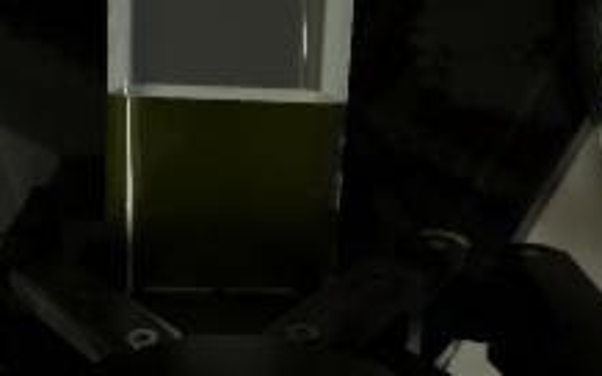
The spot at pixel column 495, row 269 is how far from the camera? Give it in millimeters. Write numbers in words.
One hundred sixty-three millimetres.

Tell me the distance between the camera and the spot at pixel column 122, row 236. Give it in millimeters. Write numbers in words.
One hundred sixty millimetres.

Find the depth of the spot at pixel column 125, row 272. Give it in millimeters. Write numbers in words.
One hundred sixty-one millimetres.

Which lies at the greater depth: the spot at pixel column 368, row 123 or the spot at pixel column 501, row 283?
The spot at pixel column 368, row 123.

Estimate depth: the spot at pixel column 285, row 371. Give it in millimeters. Write numbers in words.
Seventy-four millimetres.

Is the spot at pixel column 194, row 261 nearer than 200 millimetres to the camera or not? True or false?
True.

Estimate, in the real 3D scene, the distance from the spot at pixel column 125, row 272 to the spot at pixel column 285, row 371. Give it in millimeters. Write numbers in words.
Ninety-six millimetres.

